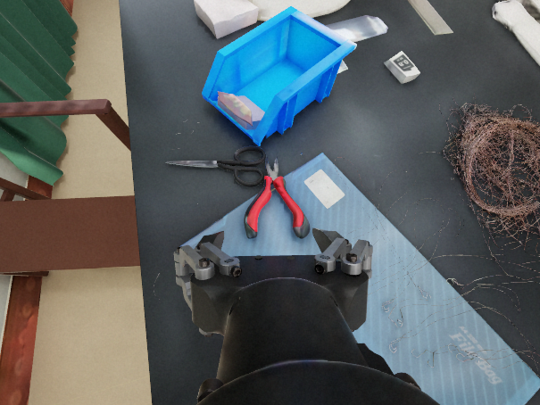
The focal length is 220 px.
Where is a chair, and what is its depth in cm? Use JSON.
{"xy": [38, 233], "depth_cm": 75.8}
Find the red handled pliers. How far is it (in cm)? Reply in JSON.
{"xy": [249, 221], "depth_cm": 27.5}
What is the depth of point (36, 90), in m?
1.09
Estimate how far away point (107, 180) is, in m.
1.16
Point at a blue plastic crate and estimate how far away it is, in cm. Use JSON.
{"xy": [293, 71], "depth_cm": 38.9}
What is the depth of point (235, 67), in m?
0.33
